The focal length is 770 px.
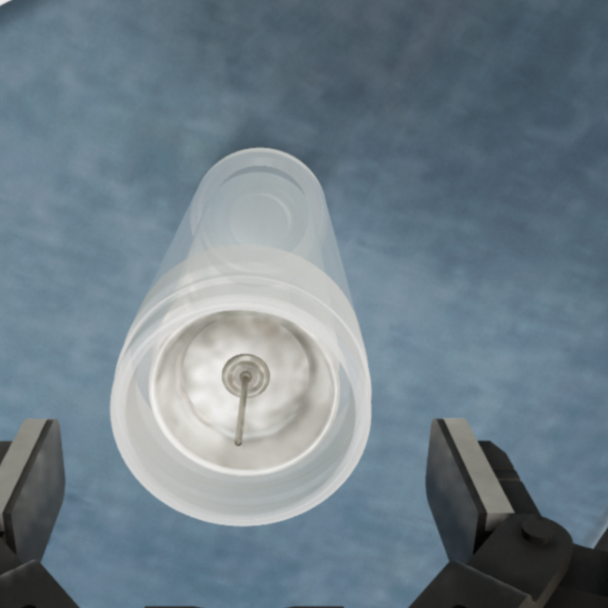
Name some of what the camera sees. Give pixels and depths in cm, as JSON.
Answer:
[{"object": "clear jar", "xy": [215, 254], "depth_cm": 19.0}]

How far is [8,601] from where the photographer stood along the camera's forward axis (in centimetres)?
10.7

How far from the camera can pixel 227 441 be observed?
0.660ft

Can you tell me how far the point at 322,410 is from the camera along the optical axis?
7.63 inches

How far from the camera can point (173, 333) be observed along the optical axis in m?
0.182

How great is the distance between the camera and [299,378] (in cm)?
19.8

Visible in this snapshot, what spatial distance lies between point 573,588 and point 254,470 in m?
0.086

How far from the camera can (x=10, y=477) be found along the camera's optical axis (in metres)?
0.146

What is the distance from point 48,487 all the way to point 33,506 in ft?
0.038

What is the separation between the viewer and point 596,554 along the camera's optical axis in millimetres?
139

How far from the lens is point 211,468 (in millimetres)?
194

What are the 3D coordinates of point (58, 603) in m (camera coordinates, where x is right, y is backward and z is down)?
(-0.035, -0.108, 0.043)

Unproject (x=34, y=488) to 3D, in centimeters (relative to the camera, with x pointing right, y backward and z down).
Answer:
(-5.4, -15.0, 3.7)
